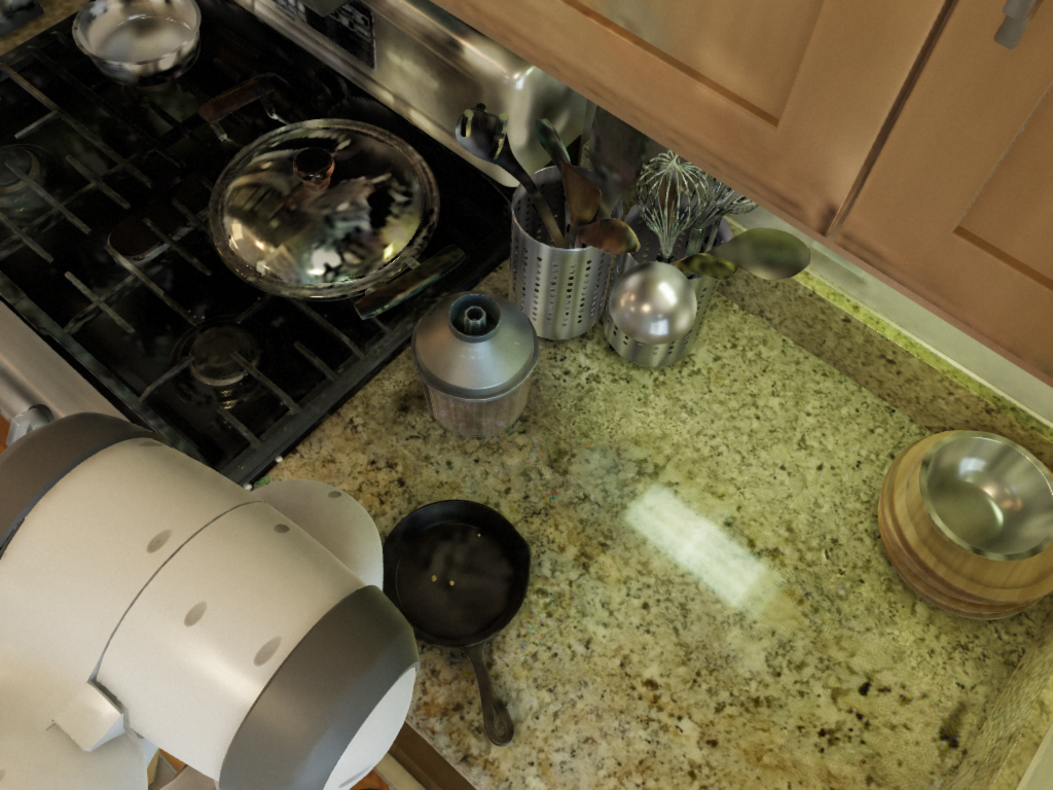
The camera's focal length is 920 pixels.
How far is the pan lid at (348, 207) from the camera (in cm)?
109.4
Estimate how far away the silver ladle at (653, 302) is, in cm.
89.9
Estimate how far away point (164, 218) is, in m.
1.20
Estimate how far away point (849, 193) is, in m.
0.55
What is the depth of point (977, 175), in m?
0.48
